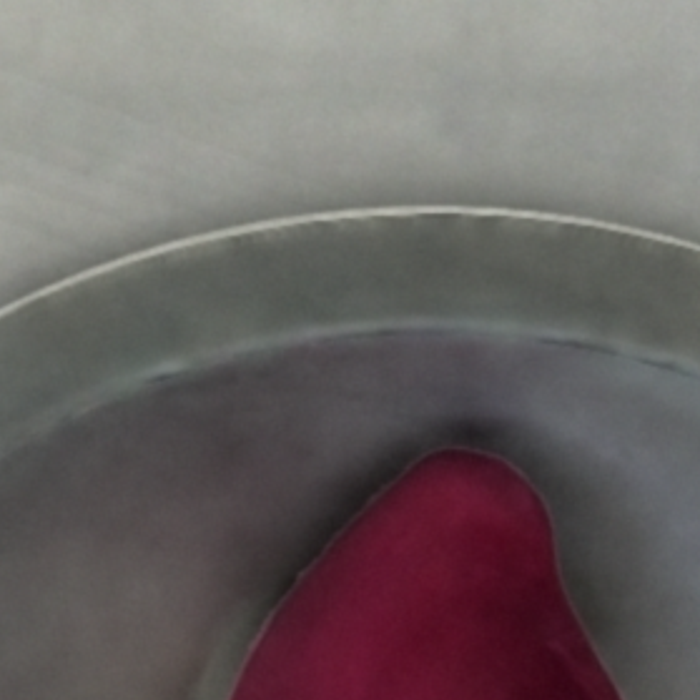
Could you estimate how far the surface at (681,475) is from the camera?
about 18.9 centimeters
What distance is the surface at (257,116) from the camera at?
about 13.7 centimeters
Identify whichever of the surface at (334,350) and the surface at (447,16) lies farther from the camera.
the surface at (334,350)
Can you tell if the surface at (234,189) is more than 20 centimeters away from the camera? Write 1 for yes and 0 for no.
0
How far does the surface at (334,350) sit from the surface at (174,304)?
about 4.0 centimeters
How long would a straight line from the surface at (257,116) to the surface at (681,475) be?
about 7.9 centimeters
the depth at the surface at (174,304)?
about 13.7 centimeters
